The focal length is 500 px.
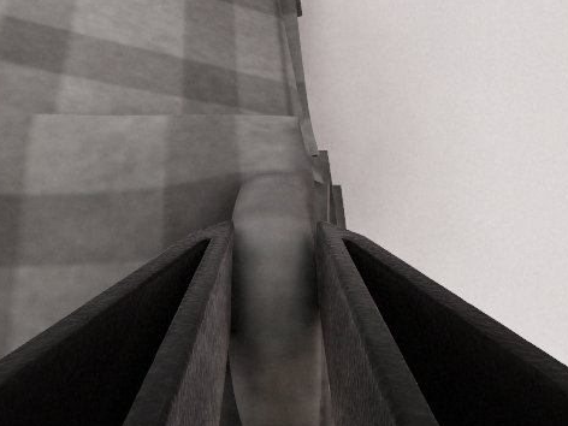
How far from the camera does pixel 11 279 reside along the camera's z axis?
0.09 m

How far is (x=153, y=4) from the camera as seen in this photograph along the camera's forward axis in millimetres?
129

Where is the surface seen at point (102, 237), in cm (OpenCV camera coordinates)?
(-3.4, 0.5, 9.1)

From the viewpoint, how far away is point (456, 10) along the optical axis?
0.627 feet

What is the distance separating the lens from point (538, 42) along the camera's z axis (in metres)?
0.19

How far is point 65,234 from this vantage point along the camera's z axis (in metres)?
0.09

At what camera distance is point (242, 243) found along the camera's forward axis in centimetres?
6.7

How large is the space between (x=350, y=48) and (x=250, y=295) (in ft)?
0.48

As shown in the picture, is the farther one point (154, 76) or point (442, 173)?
point (442, 173)

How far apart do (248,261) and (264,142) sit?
3.8 centimetres

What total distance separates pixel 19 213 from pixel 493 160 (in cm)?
15.4

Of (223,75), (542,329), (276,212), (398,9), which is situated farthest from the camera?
(398,9)

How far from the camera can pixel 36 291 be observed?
0.09m

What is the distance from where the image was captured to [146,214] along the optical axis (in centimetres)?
9.2

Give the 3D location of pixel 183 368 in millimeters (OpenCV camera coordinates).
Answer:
(-6, 10, 31)

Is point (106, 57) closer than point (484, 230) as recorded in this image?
Yes

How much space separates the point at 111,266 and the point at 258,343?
1.56 inches

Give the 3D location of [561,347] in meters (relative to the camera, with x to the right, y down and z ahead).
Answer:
(0.092, 0.045, 0.167)

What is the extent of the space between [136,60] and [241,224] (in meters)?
0.07

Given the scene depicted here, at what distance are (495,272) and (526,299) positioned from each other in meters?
0.01

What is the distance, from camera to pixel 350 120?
7.14 inches

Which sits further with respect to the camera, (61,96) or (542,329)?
(542,329)

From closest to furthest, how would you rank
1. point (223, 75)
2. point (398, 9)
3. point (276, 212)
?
point (276, 212) → point (223, 75) → point (398, 9)
